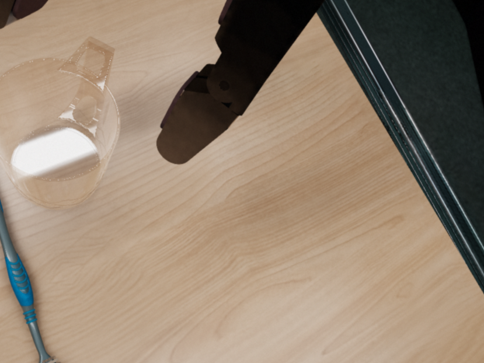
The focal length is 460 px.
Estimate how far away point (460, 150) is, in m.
1.281
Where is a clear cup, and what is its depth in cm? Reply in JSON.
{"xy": [42, 139], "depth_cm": 36.1}
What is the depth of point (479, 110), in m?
1.331
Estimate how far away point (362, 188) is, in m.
0.430
